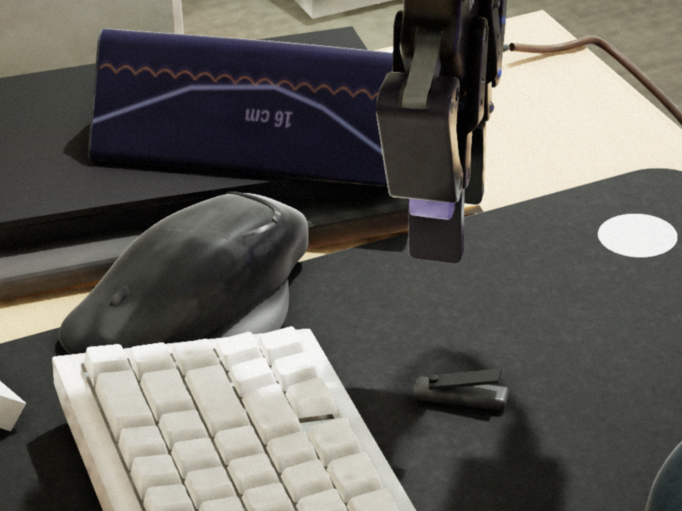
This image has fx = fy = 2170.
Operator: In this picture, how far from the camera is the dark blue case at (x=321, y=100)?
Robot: Its depth is about 1.04 m.
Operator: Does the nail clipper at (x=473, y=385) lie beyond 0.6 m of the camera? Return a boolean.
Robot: true
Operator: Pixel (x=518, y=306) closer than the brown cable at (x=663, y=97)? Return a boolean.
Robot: true
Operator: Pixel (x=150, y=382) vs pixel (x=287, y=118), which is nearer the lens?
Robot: Pixel (x=150, y=382) is closer to the camera.
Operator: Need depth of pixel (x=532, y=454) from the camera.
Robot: Roughly 0.91 m from the viewpoint.
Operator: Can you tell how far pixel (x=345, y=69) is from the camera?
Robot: Depth: 1.03 m.
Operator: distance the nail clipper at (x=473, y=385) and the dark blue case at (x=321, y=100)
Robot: Close to 0.18 m.
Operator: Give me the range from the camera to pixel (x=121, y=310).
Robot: It's 0.96 m away.
